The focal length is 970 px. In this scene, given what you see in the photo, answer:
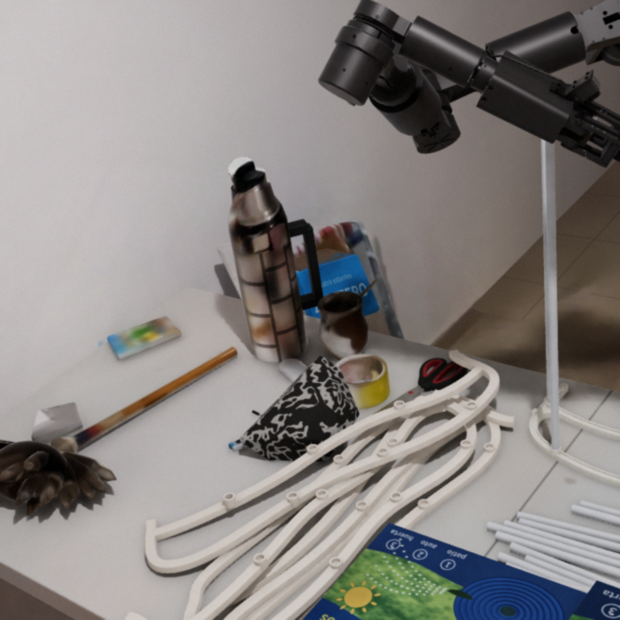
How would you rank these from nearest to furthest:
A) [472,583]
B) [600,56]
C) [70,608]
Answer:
[472,583], [70,608], [600,56]

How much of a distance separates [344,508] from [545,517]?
27.4 centimetres

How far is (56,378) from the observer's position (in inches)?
70.35

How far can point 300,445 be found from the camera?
1.45 meters

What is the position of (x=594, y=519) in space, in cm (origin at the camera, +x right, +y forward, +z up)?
(37.6, 128.6, -27.7)

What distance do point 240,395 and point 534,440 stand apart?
50.0 centimetres

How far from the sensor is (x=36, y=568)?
1354 millimetres

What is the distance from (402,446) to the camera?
4.527 feet

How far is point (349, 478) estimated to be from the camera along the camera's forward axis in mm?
1368

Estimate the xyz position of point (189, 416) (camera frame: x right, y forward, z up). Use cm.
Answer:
(-20.1, 162.0, -17.8)

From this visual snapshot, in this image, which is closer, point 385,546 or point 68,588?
point 385,546

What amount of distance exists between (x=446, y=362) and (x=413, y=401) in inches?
7.46

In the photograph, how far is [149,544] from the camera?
134.3 cm

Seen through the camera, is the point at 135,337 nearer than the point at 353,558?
No

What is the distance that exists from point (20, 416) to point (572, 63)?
1.07m

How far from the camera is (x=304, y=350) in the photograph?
174.4cm

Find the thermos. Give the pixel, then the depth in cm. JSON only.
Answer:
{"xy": [279, 320], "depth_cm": 168.0}

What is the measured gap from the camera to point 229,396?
5.430ft
